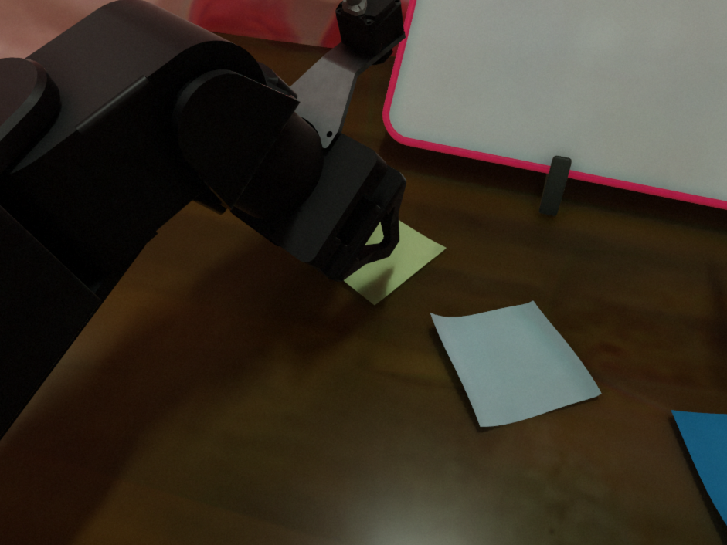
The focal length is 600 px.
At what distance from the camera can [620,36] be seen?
0.439 meters

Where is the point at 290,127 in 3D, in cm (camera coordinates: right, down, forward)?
(-3.4, -6.7, 27.6)

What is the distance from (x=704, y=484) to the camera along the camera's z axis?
295 millimetres

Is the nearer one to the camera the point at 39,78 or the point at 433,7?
the point at 39,78

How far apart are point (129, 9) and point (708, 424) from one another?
13.57 inches

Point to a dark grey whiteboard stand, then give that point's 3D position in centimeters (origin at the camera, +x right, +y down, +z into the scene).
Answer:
(547,207), at (13.6, -4.8, 44.2)

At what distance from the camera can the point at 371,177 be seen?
0.957ft

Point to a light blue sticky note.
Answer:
[489,349]

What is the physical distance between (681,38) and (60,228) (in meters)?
0.430

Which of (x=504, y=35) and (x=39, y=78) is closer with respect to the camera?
(x=39, y=78)

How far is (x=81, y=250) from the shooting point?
0.221 meters

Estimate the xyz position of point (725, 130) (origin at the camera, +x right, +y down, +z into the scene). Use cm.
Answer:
(25.5, -10.1, 42.4)

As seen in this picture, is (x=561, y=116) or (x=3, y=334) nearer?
(x=3, y=334)

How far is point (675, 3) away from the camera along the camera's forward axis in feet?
1.420

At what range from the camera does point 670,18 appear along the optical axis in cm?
43.3

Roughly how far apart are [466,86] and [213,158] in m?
0.284

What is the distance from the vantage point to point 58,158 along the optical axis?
194 millimetres

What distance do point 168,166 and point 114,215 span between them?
0.089ft

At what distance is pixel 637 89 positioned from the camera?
1.429 ft
